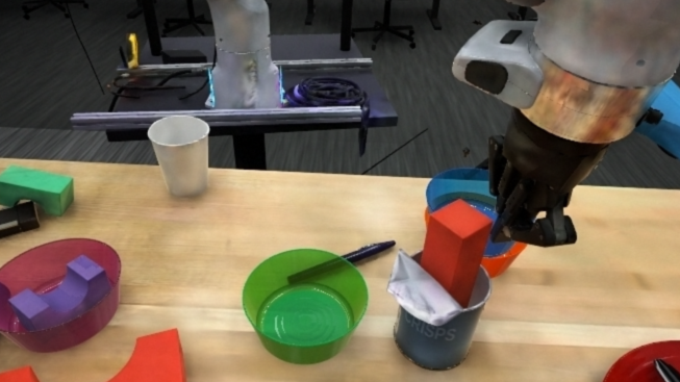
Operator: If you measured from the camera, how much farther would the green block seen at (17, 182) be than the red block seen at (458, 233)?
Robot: ~197 millimeters.
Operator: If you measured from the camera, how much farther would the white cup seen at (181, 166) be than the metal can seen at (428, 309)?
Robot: ~226 millimeters.
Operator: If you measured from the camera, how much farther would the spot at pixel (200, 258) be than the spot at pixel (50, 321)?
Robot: ~107 millimeters.
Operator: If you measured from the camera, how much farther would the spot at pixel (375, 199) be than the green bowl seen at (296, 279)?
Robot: ~143 millimeters.
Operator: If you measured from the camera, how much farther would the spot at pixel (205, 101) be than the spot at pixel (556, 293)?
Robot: ~505 millimeters.
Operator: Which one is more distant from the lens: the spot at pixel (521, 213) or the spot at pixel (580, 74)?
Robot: The spot at pixel (521, 213).
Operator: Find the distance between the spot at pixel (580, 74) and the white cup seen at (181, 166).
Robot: ~466 millimeters.
